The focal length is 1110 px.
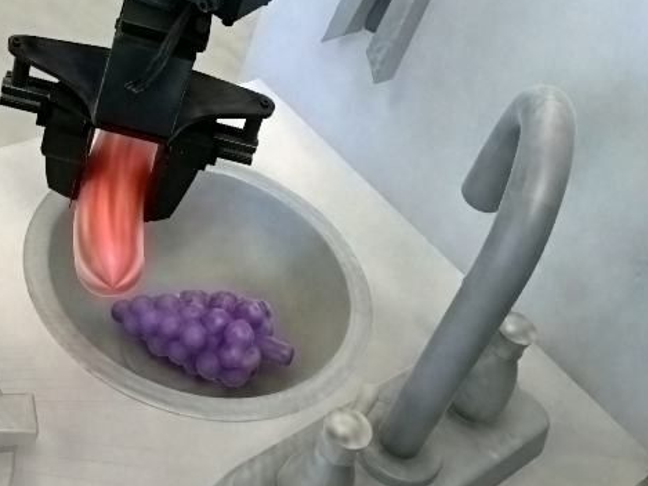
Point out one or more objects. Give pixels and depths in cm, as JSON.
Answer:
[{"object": "tap handle", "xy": [315, 472], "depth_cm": 39.5}, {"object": "spout", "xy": [536, 118], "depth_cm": 38.3}, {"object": "purple toy grapes", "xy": [183, 330], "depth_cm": 51.2}]

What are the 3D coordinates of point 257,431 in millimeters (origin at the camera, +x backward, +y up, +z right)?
(-454, -76, -27)

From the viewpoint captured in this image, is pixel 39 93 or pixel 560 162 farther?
pixel 39 93

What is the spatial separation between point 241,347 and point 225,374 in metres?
0.018

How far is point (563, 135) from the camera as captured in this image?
0.377m

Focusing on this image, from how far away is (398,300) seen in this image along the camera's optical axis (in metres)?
0.536

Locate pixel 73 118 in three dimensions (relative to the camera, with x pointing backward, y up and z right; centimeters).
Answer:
(-40.5, 4.6, -9.3)

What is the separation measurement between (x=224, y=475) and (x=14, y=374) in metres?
0.091

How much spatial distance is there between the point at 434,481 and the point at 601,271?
0.128 m

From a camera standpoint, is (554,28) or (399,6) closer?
(554,28)

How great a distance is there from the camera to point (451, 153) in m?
0.545

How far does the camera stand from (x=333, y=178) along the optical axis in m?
0.585

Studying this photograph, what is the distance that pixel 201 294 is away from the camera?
0.527 m

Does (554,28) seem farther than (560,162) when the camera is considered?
Yes

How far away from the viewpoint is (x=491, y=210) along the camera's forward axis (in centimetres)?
45.8

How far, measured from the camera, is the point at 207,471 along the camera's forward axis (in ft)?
1.420

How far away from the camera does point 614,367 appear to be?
51.7cm

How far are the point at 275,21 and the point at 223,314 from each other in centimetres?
18.2
